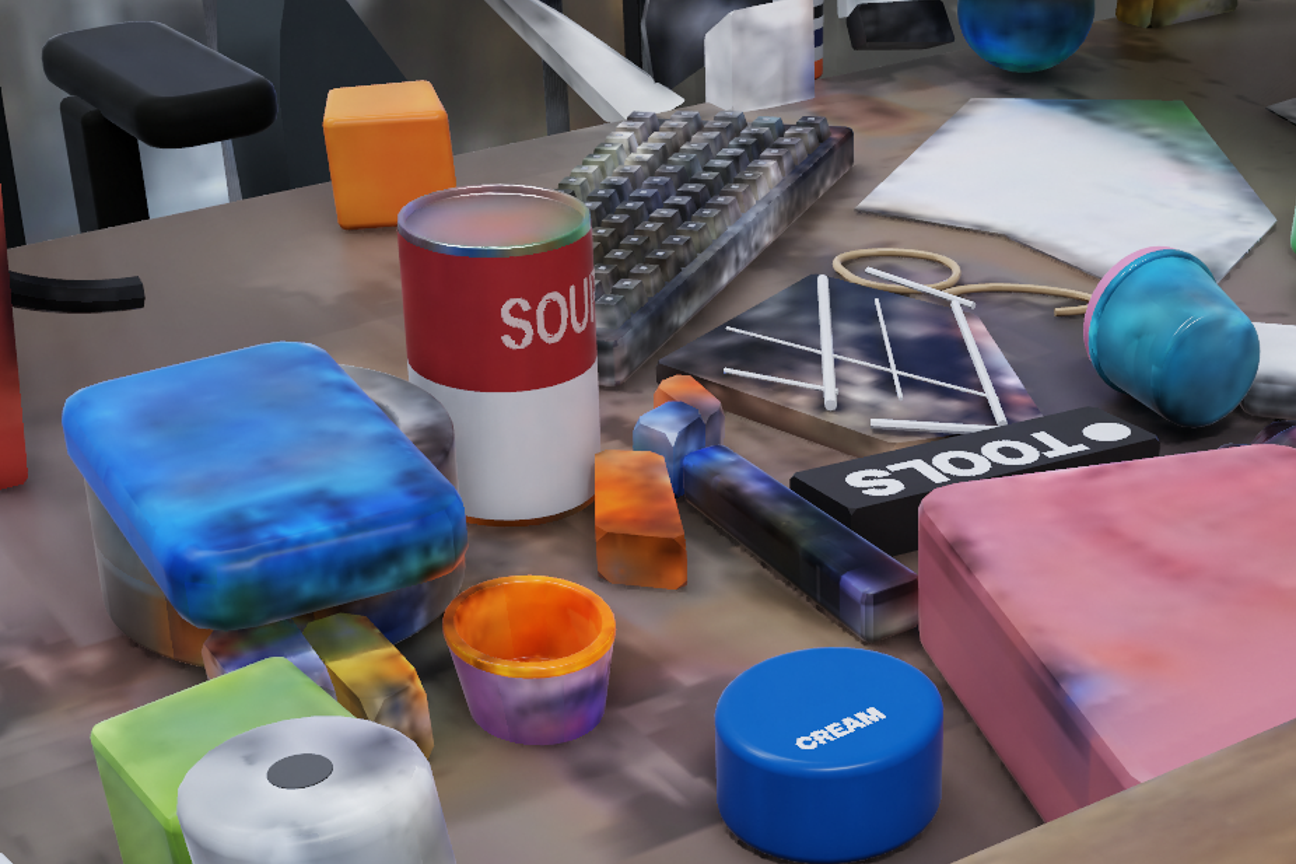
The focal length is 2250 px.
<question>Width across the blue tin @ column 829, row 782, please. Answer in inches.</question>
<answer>2</answer>
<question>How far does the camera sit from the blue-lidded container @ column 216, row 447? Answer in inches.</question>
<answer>25</answer>
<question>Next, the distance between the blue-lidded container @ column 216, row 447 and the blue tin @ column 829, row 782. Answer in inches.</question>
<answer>8</answer>
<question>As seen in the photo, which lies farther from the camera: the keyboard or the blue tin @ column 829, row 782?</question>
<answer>keyboard</answer>
